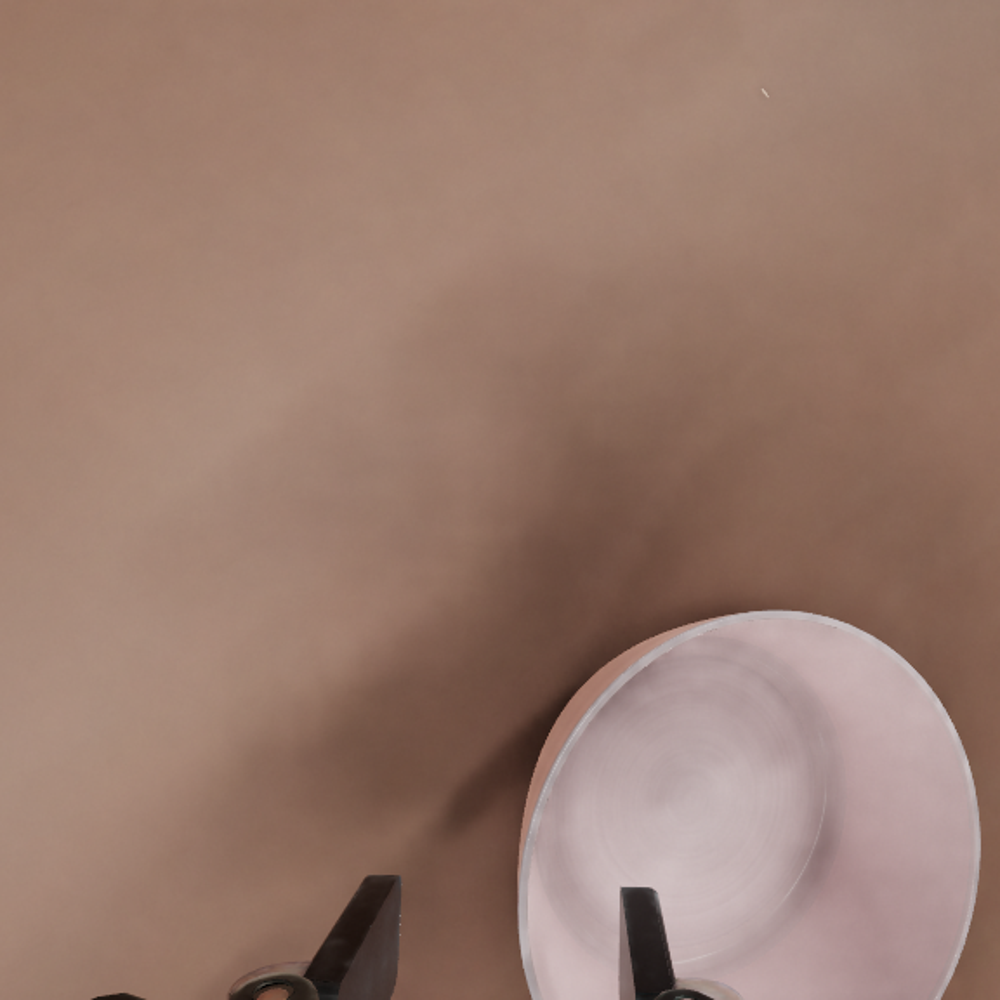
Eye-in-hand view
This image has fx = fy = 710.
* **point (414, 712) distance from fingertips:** 6 centimetres
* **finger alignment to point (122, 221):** 10 centimetres to the left; 16 centimetres up
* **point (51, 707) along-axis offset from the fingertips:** 2 centimetres
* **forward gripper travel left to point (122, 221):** 2 centimetres
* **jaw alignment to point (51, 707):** 11 centimetres to the left; 4 centimetres up
